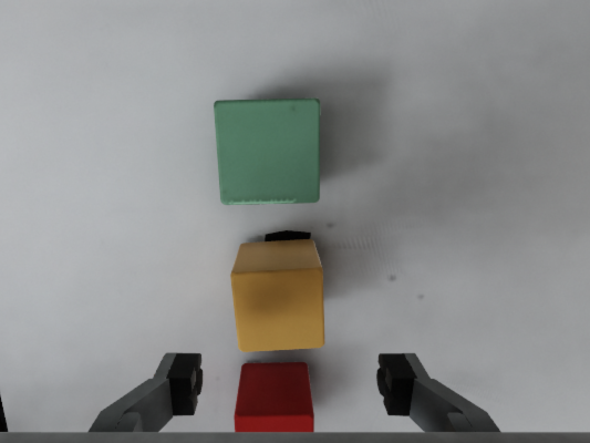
- Check whether the distance from the camera to the point at <563, 102> exceeds 8.9 centimeters.
- Yes
- what is distance of the yellow block located at <265, 315> to the camera
Tell me briefly.
- It's roughly 17.6 centimeters from the lens.
- Which is nearer to the camera, would you say: the point at <168, 137> or the green block located at <287, 131>? Tell me briefly.
- Pretty sure it's the green block located at <287, 131>.
